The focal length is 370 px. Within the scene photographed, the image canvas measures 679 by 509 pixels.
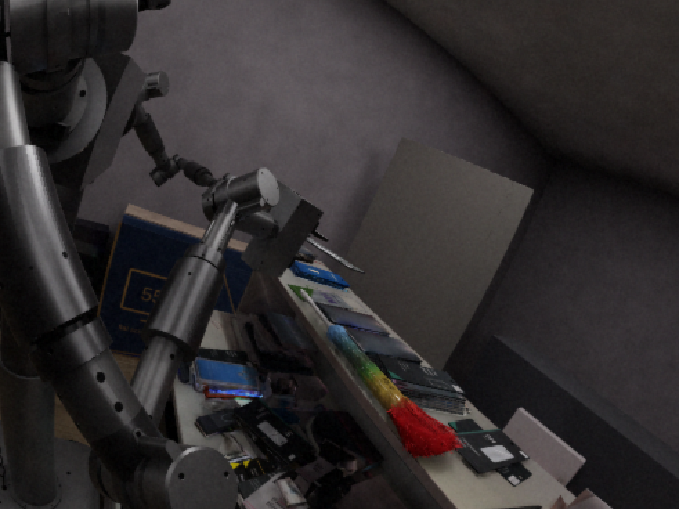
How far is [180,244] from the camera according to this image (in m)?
1.902

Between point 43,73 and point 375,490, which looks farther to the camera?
point 375,490

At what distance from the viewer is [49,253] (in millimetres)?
169

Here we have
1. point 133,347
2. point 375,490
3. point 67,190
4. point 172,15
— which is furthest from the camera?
point 133,347

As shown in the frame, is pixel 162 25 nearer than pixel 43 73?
No

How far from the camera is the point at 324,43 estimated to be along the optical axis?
207.0 centimetres

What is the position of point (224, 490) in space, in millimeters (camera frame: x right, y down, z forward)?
(-74, 152, 196)

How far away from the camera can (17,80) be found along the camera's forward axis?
16.9 cm

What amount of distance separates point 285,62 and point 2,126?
2167 mm

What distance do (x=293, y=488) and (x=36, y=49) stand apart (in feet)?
2.574

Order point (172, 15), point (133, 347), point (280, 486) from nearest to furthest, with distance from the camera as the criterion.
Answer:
point (280, 486) → point (172, 15) → point (133, 347)

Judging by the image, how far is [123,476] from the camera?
181 mm

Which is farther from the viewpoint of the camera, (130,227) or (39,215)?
(130,227)

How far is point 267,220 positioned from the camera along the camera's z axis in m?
0.573

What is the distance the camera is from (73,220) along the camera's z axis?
57.2cm

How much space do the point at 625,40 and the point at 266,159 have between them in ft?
7.128

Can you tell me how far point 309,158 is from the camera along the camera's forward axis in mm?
2331

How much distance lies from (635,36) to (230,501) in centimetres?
212.0

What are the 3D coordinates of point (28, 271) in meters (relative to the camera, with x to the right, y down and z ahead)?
(-0.177, 0.011, 0.157)

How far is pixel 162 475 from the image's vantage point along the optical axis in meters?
0.170

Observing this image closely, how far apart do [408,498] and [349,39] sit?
2.430 m

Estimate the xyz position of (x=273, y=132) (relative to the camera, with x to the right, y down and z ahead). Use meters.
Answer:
(-0.413, -0.753, 2.164)

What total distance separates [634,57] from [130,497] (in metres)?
2.305
